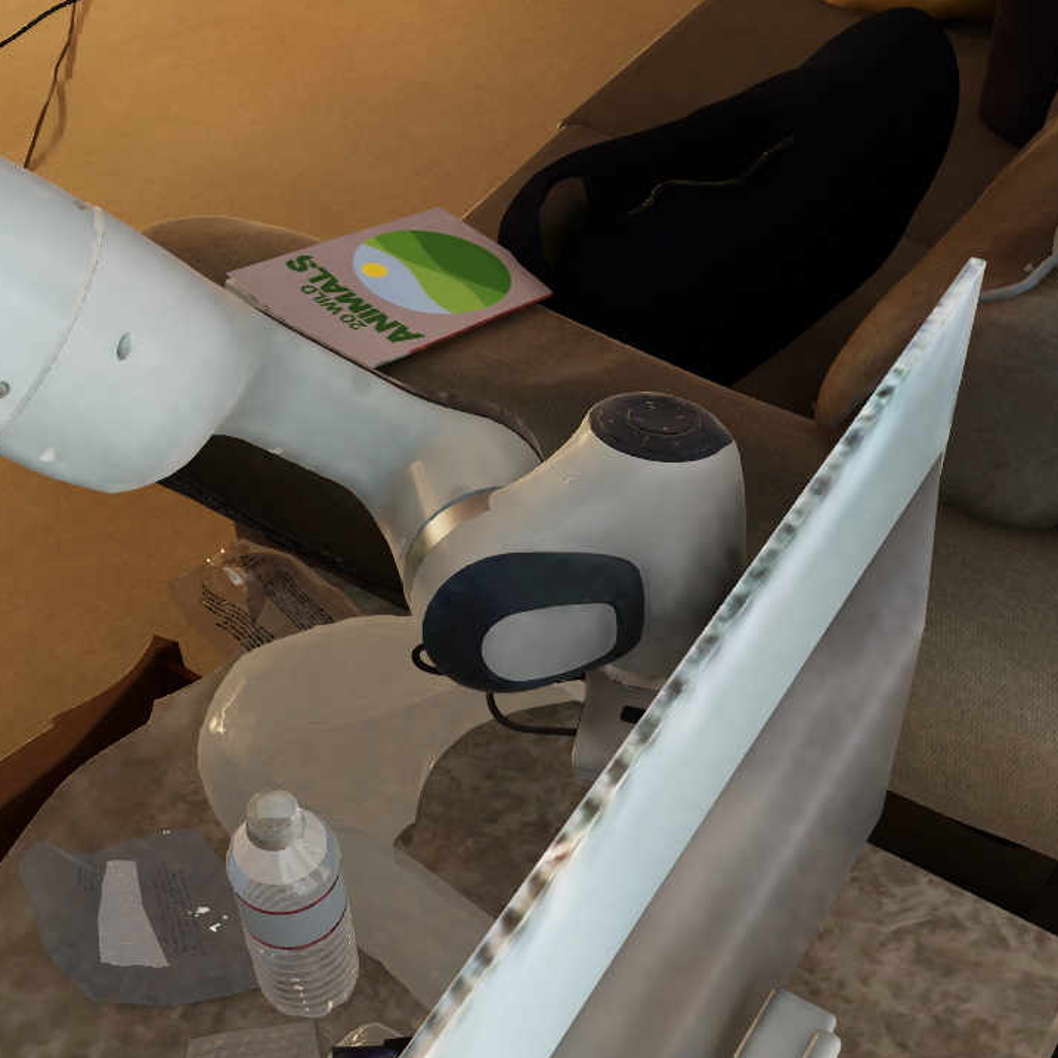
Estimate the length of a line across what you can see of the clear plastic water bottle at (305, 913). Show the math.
Real size ≈ 6.3 cm
Edge pixels: (242, 927), (349, 904)
Apparent size = sqrt((349 - 242)^2 + (927 - 904)^2) = 109 px
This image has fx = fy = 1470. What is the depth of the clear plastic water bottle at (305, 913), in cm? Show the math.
Depth = focal length * real size / apparent size = 1470 * 6.3 / 109 = 85.0 cm
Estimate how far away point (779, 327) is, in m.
1.325
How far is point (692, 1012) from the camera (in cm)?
60.7
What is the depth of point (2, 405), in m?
0.570
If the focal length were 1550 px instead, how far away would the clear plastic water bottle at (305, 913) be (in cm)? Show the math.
Depth = focal length * real size / apparent size = 1550 * 6.3 / 109 = 89.6 cm
